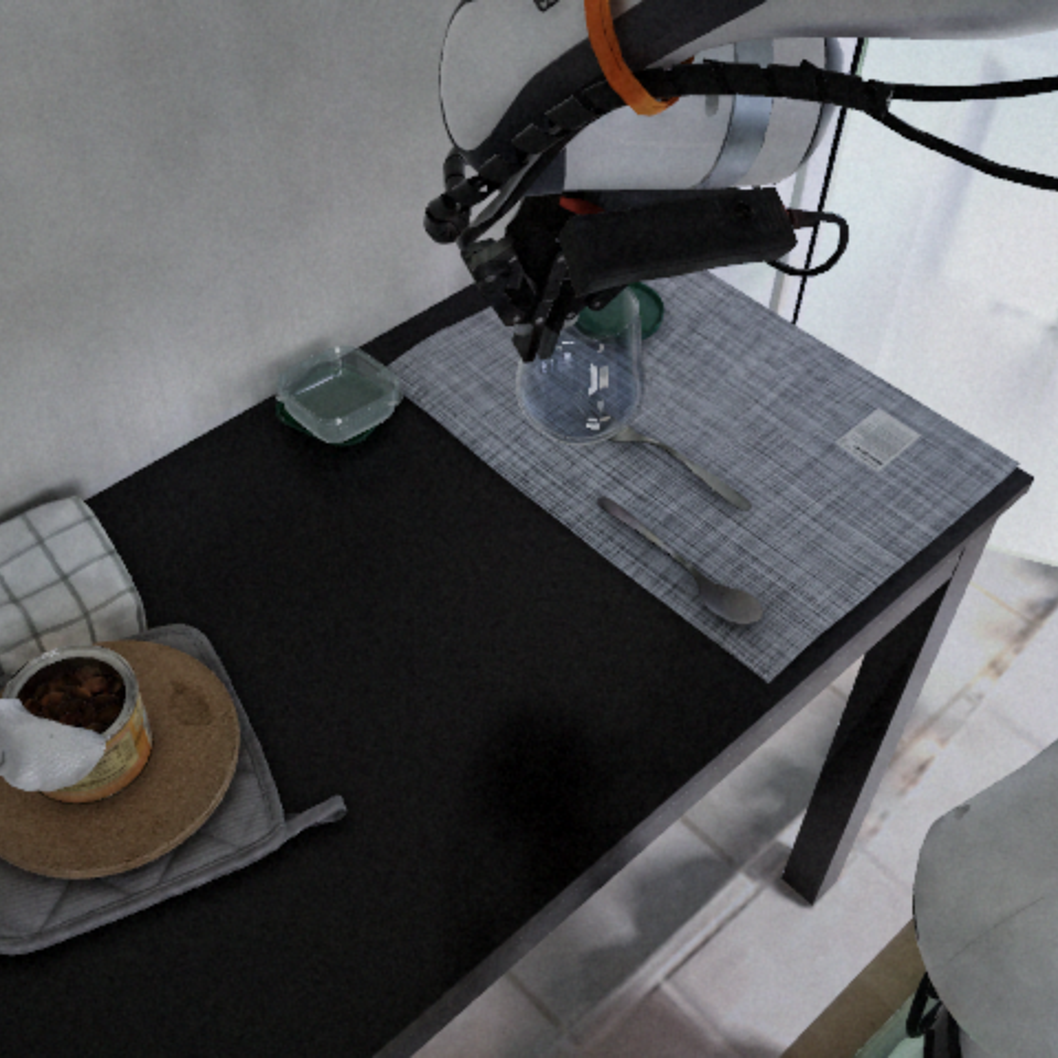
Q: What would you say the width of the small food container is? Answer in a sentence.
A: The width across the small food container works out to 8.9 centimeters.
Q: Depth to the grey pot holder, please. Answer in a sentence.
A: The distance between the camera and the grey pot holder comes out to 88.1 centimeters.
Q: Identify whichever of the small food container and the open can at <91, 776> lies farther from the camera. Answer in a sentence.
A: Of the small food container and the open can at <91, 776>, the more remote from the camera is the small food container.
